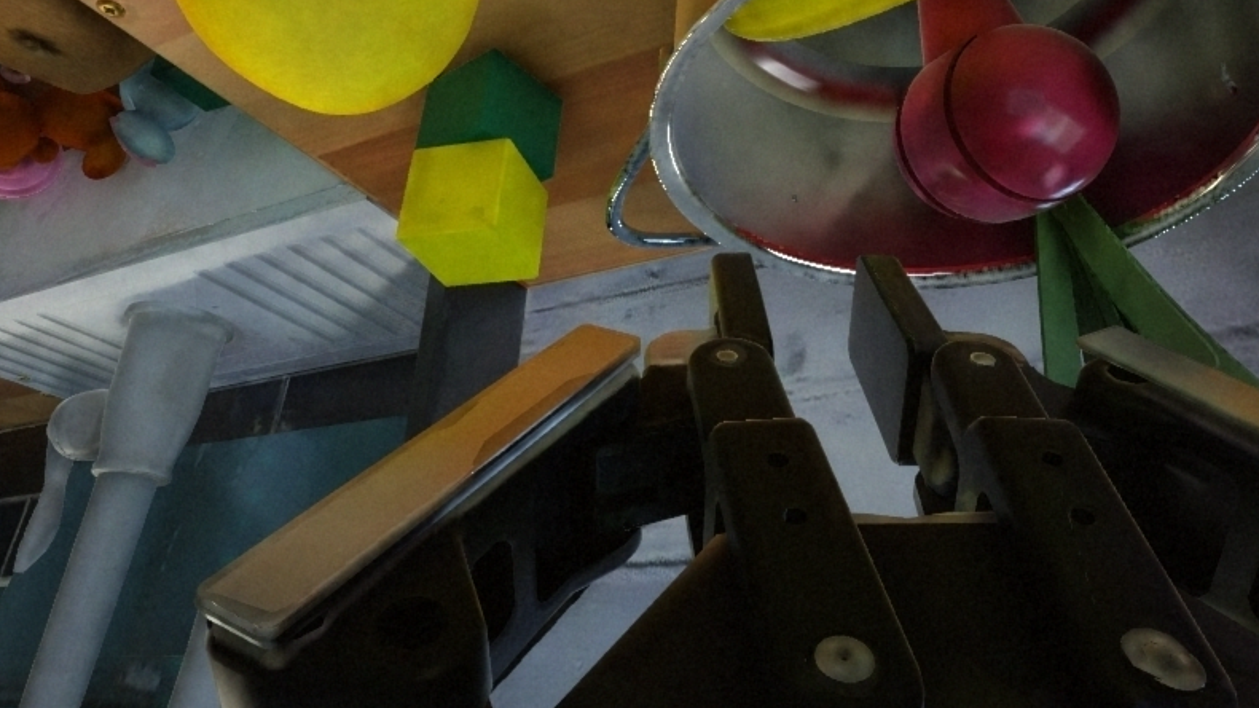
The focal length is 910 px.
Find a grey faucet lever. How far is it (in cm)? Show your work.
Location: (83, 420)
Endpoints: (47, 548), (84, 392)
Size in pixels = √((84 - 47)² + (548 - 392)²) = 160 px
Actual size ≈ 7.1 cm
Depth = focal length · actual size / size in pixels = 910 · 7.1 / 160 = 40.4 cm
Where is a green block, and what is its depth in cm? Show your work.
Location: (477, 114)
Endpoints: (427, 91), (559, 126)
Size in pixels = √((559 - 427)² + (126 - 91)²) = 137 px
Actual size ≈ 4.0 cm
Depth = focal length · actual size / size in pixels = 910 · 4.0 / 137 = 26.6 cm
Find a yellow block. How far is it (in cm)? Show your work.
Location: (470, 208)
Endpoints: (398, 219), (546, 205)
Size in pixels = √((546 - 398)² + (219 - 205)²) = 149 px
Actual size ≈ 4.2 cm
Depth = focal length · actual size / size in pixels = 910 · 4.2 / 149 = 25.7 cm
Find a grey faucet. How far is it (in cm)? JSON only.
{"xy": [121, 509], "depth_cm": 38.4}
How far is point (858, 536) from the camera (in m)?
0.09
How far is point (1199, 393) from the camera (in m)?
0.11
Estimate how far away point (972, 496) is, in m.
0.10
